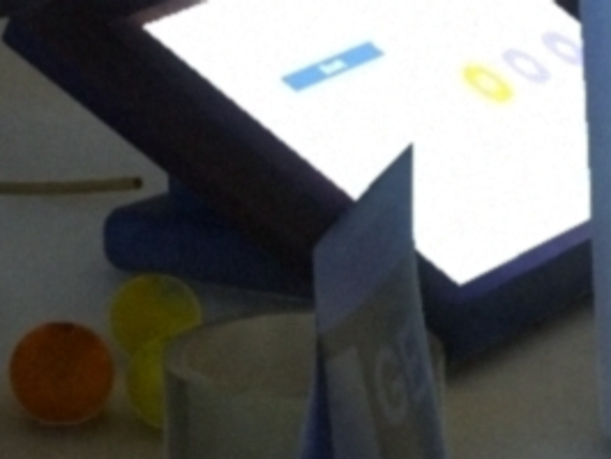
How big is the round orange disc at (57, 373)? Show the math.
True size ≈ 3.5 cm
Edges: (9, 373), (114, 373)
Size in the image = 114 - 9 = 105 px
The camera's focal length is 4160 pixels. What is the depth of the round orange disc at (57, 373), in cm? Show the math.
Depth = focal length × true size / size in the image = 4160 × 3.5 / 105 = 138.7 cm
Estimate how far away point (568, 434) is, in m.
1.391
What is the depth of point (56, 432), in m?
1.394
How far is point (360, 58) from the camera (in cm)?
156.7
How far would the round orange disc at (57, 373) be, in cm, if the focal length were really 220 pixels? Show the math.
Depth = focal length × true size / size in the image = 220 × 3.5 / 105 = 7.3 cm
